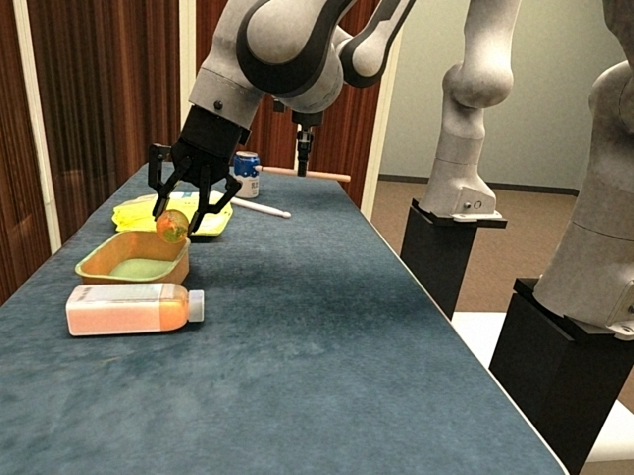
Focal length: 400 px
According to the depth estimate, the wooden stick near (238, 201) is 1.010 m from the camera.
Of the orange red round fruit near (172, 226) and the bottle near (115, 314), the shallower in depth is the bottle.
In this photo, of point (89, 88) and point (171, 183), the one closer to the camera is point (171, 183).
